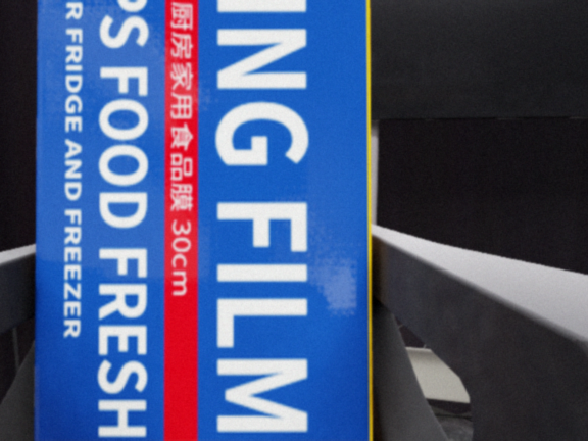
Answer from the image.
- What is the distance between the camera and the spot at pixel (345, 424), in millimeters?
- roughly 78 mm
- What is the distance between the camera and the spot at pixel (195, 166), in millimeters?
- roughly 78 mm
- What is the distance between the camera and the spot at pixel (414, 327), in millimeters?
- roughly 64 mm
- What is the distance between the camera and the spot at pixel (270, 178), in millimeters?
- roughly 78 mm
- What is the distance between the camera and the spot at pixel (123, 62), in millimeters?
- roughly 77 mm
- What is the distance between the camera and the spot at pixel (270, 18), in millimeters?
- roughly 79 mm
